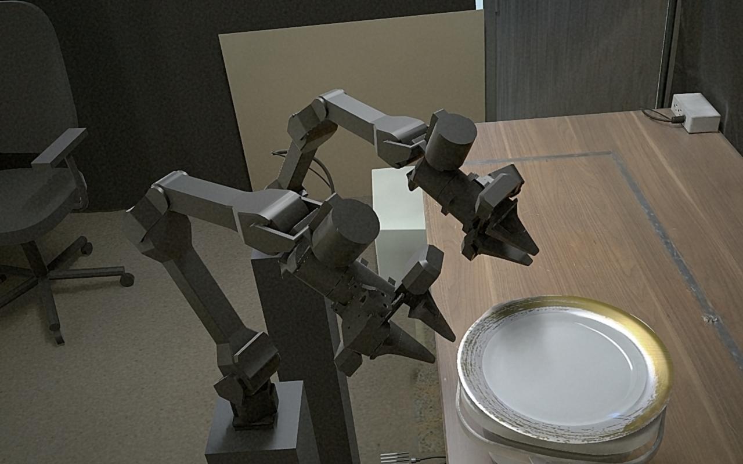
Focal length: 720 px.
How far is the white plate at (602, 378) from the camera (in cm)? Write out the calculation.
Physical size ≈ 25.6 cm
Edges: (457, 357), (674, 381)
Size in pixels = √((674 − 457)² + (381 − 357)²) = 218 px
Depth = focal length × physical size ÷ size in pixels = 720 × 25.6 ÷ 218 = 84.6 cm
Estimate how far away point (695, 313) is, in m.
1.238
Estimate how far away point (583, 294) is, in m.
1.306
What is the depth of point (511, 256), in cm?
101.8
